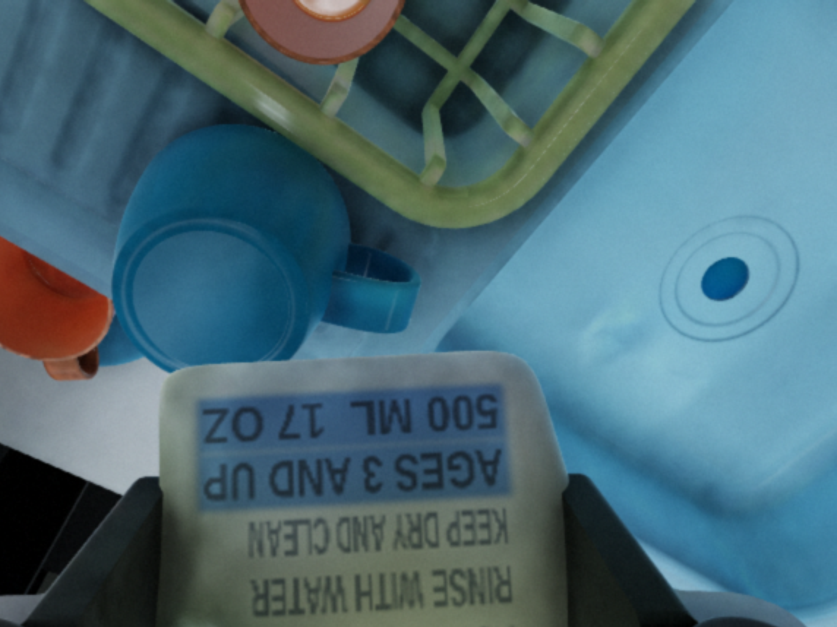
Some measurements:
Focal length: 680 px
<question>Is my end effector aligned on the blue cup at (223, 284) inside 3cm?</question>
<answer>No.</answer>
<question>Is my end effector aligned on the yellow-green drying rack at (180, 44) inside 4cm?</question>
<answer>No.</answer>
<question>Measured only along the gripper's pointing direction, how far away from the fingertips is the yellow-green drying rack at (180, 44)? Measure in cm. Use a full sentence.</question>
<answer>In the gripper's forward direction, the gap from the tips to the yellow-green drying rack at (180, 44) measures 6.7cm.</answer>
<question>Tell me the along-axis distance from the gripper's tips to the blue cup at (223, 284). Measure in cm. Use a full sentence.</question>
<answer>The blue cup at (223, 284) lies ahead of the gripper tips, along the gripper axis, by 4.3cm.</answer>
